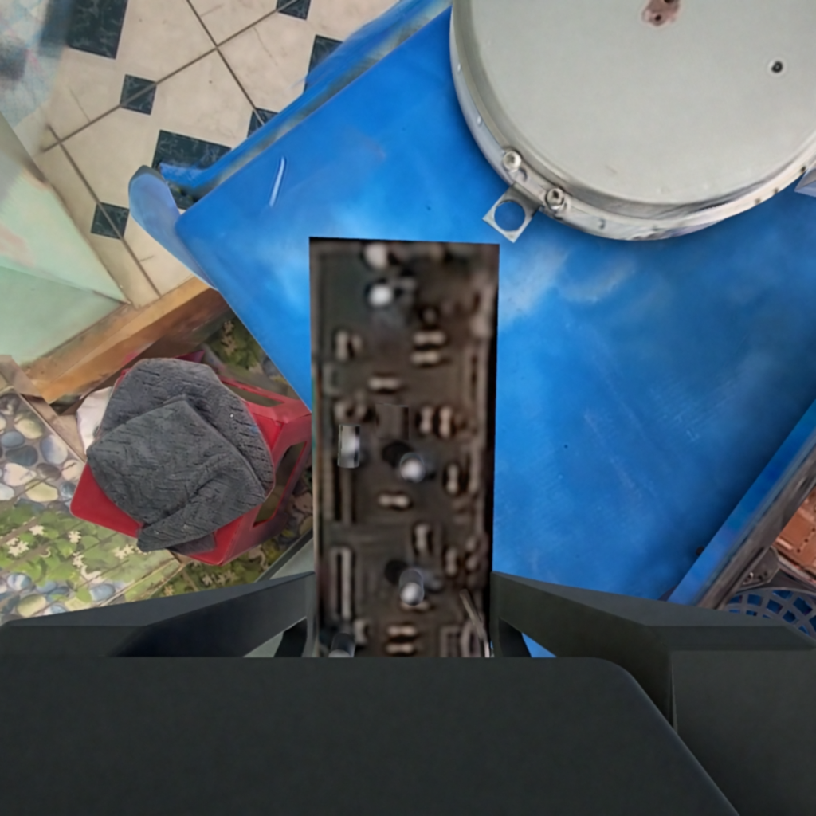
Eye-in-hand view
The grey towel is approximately 9.3 inches in width.
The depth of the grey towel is 20.9 inches.
